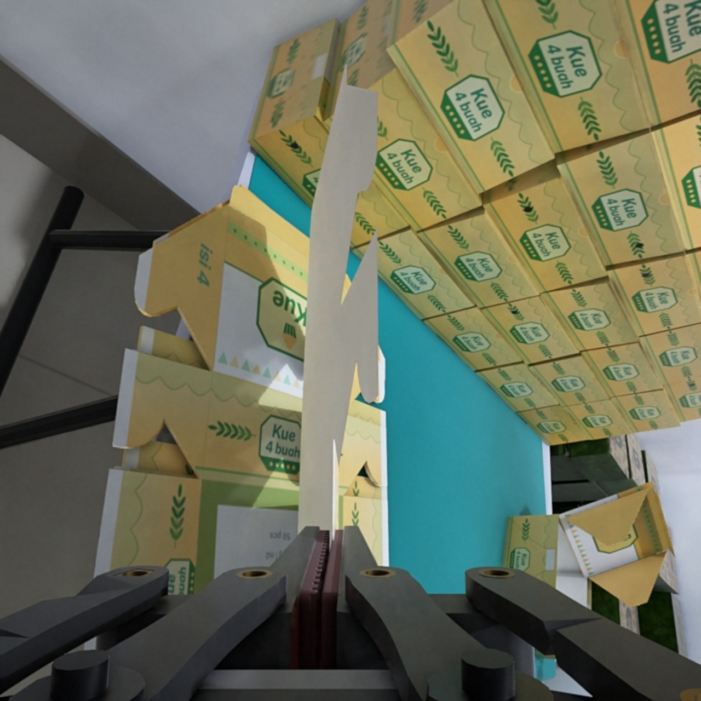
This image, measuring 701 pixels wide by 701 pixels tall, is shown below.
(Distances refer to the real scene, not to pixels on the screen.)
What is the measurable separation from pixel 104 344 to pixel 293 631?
2.224 ft

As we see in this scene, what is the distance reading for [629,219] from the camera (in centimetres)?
48.6

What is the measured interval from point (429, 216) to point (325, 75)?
0.475ft

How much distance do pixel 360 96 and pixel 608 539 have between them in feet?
2.042

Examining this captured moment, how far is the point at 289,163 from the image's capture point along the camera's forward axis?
46.7 cm

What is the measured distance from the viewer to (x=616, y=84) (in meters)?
0.384

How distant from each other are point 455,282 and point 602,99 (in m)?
0.225

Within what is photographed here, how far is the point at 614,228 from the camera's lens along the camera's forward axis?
19.59 inches

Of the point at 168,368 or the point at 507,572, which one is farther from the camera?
the point at 168,368

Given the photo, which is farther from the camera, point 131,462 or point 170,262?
point 170,262

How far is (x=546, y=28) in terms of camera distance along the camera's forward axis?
0.360m

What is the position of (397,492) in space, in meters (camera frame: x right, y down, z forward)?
(0.045, 0.135, 0.541)

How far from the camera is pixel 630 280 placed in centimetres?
55.6

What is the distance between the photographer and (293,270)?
453 millimetres

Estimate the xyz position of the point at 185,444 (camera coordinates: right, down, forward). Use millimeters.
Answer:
(-97, 56, 335)

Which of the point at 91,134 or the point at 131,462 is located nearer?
the point at 131,462

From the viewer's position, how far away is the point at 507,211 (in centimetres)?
49.1

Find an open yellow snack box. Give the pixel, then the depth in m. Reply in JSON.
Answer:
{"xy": [566, 550], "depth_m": 0.770}
